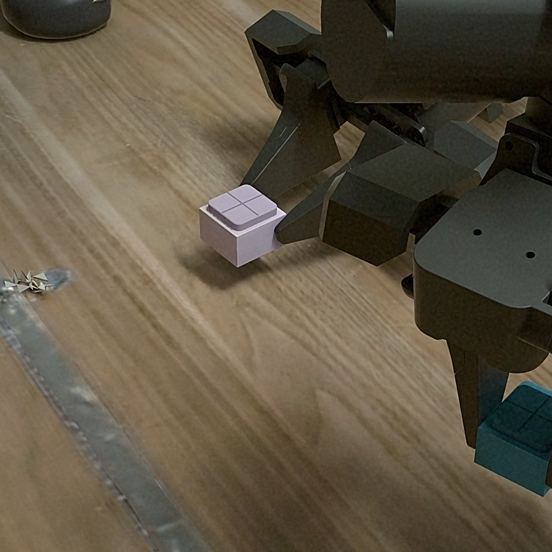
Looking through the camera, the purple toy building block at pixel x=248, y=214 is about 76.3 cm away.
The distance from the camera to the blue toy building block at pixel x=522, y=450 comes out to 59.0 cm.
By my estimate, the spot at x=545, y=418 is 59.7 cm from the camera.
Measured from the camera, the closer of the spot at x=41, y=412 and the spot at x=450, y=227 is the spot at x=450, y=227.
